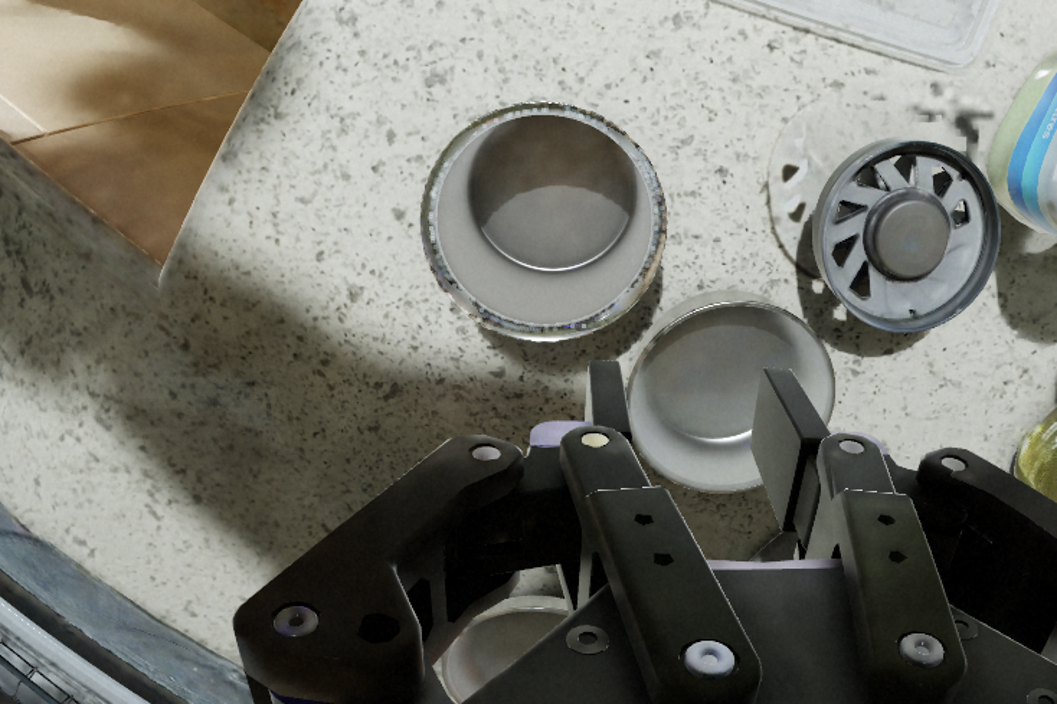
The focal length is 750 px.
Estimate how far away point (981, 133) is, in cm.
36.7
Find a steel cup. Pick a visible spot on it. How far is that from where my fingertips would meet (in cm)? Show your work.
Where the fingertips would meet: pixel (686, 401), depth ≈ 17.5 cm
Steel cup: pixel (542, 208), depth ≈ 39.0 cm
Forward = object depth - fingertip depth = 39.0 - 17.5 = 21.5 cm
Right of the fingertips ≈ -4.2 cm
Down from the fingertips ≈ -8.0 cm
Total distance = √(forward² + right² + down²) = √(21.5² + (-4.2)² + (-8.0)²) = 23.3 cm
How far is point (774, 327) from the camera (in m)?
0.410
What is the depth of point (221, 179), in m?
0.388
